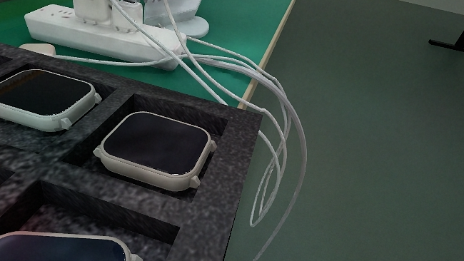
[request] I'm about to grab the smartwatch at (x=154, y=155). How wide is it? I need it in millimeters.
[reply] Just about 48 millimetres.
[request] Which is nearest the camera out of the smartwatch at (x=154, y=155) and the white cable at (x=172, y=21)?
[reply] The smartwatch is closer.
